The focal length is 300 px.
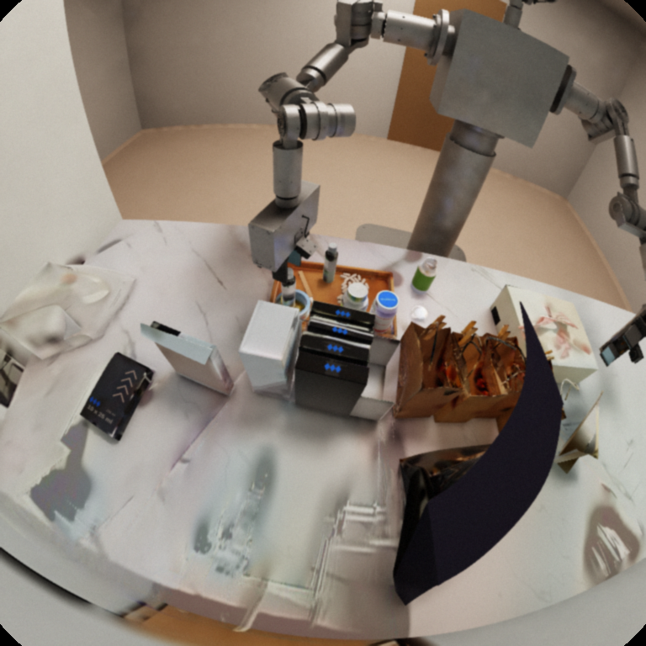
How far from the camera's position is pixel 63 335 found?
0.527m

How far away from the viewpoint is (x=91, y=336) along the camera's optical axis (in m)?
0.575

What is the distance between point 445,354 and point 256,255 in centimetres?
35.5

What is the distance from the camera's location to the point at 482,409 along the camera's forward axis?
484 mm

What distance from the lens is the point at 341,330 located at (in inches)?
18.22

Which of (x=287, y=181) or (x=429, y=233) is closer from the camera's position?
(x=287, y=181)

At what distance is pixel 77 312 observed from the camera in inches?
20.66

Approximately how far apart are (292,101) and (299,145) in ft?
0.276

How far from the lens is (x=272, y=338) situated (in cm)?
42.7

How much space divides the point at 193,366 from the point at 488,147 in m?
0.875

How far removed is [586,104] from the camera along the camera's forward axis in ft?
1.426

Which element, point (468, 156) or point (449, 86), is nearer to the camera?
point (449, 86)

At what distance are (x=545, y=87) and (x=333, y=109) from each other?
604 millimetres

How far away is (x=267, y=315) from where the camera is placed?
1.468 feet

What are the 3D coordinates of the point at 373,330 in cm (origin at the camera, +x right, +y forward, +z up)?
(7.7, 46.7, -1.2)

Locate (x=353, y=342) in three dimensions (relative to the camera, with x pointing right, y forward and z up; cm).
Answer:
(4.6, 45.2, -3.0)

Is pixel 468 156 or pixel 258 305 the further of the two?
pixel 468 156
